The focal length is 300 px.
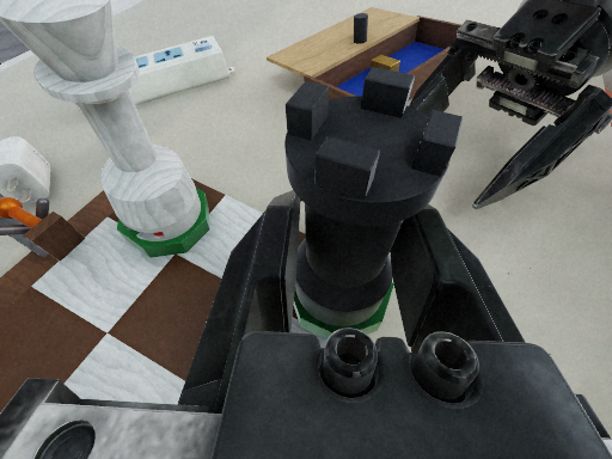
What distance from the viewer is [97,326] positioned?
0.140 metres

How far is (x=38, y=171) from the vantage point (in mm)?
261

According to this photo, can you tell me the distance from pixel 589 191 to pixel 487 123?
95 mm

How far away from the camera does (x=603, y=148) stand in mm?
227

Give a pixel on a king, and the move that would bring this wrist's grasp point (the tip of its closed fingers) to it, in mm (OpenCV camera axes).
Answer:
(142, 191), offset (-86, -3, 20)

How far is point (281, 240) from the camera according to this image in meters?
0.069

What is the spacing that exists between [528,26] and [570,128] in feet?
0.193

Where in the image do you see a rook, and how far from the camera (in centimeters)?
(346, 161), 5.5 centimeters

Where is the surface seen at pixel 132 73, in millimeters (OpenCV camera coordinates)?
(-56, -50, 95)

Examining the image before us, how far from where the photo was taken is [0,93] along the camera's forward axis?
42.1 cm

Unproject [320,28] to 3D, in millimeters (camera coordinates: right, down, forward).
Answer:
(22, -299, 438)

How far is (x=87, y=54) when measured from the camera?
8.3cm

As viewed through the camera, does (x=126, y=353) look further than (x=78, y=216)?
No

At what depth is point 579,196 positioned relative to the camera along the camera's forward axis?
0.202 meters

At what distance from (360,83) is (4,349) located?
0.335 metres

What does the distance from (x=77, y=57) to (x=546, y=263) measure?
0.237m

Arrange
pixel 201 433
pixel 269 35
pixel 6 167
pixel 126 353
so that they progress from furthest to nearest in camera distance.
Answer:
1. pixel 269 35
2. pixel 6 167
3. pixel 126 353
4. pixel 201 433

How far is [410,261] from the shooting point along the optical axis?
7.7cm

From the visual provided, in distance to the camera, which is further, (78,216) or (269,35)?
(269,35)

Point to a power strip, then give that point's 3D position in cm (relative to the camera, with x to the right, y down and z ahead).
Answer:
(206, 69), at (-11.9, -19.0, 35.2)
